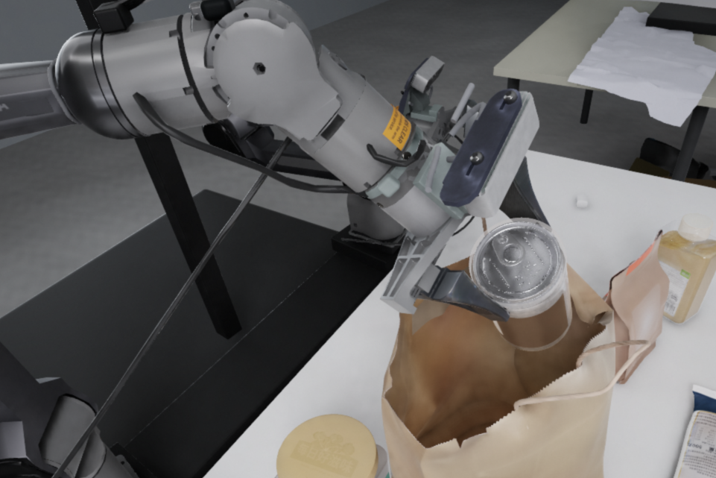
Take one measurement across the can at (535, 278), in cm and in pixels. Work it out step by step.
Actual size ≈ 5.9 cm
Edges: (494, 300), (566, 263)
Size in pixels = sqrt((566 - 494)^2 + (300 - 263)^2) = 81 px
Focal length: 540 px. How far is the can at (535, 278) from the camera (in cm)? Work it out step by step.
Distance = focal length * actual size / size in pixels = 540 * 5.9 / 81 = 39.3 cm
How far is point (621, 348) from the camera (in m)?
0.692
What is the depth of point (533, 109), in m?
0.308
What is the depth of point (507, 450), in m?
0.394
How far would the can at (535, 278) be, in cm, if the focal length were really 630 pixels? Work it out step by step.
Distance = focal length * actual size / size in pixels = 630 * 5.9 / 81 = 45.9 cm
